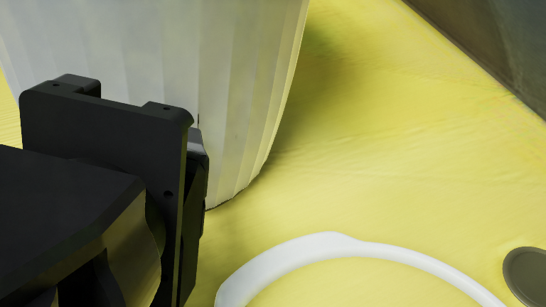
1. How far is point (231, 127) located from point (283, 4) in cm? A rough figure will do. Say it as you would aloud.
Eight centimetres.
2. Which sits closer to the camera, point (283, 4) or point (48, 165), in this frame?
Point (48, 165).
3. How far into the scene is point (231, 127), counting from the camera in cm? A rough figure will do. Say it as you would aloud.
Thirty-two centimetres.
4. What distance separates point (48, 165) from point (183, 86) in cm? A rough figure will do. Say it as you would aloud.
Twelve centimetres.
